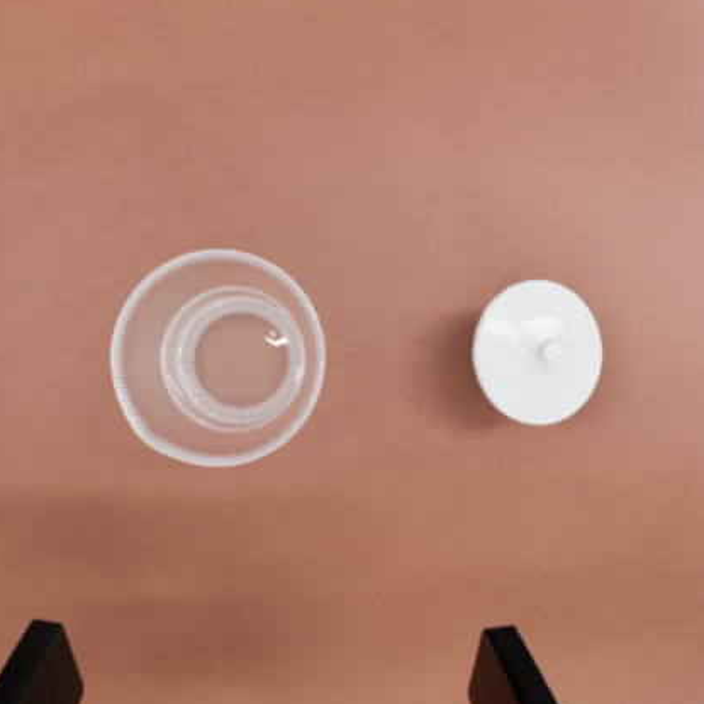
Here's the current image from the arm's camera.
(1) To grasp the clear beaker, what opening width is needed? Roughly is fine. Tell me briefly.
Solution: About 2 in, judging by the image.
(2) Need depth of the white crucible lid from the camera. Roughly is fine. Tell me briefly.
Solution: Approximately 7 in.
